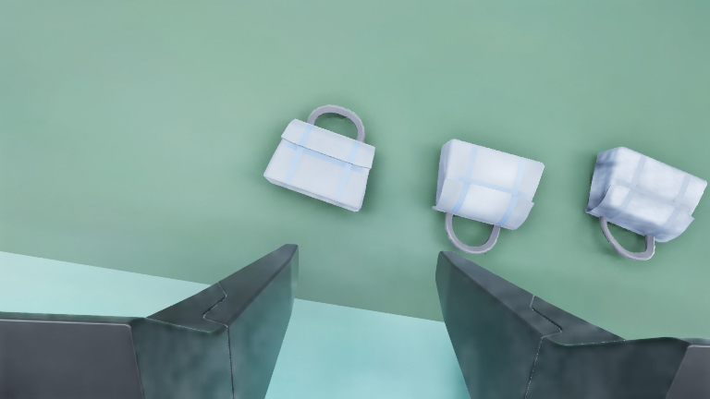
Q1. Are the gripper fingertips closer than 10 cm to the doll purse located at [639, 179]?
A) Yes
B) No
A1. B) No

Q2. Are the gripper fingertips closer than 3 cm to the purse located at [476, 190]?
A) No
B) Yes
A2. A) No

Q3. Are the gripper fingertips closer than 6 cm to the spot at [398, 24]?
A) Yes
B) No
A3. B) No

Q4. Are the gripper fingertips closer than 4 cm to the spot at [247, 151]?
A) Yes
B) No
A4. B) No

Q5. Are the gripper fingertips closer than 3.5 cm to the spot at [430, 345]?
A) Yes
B) No
A5. B) No

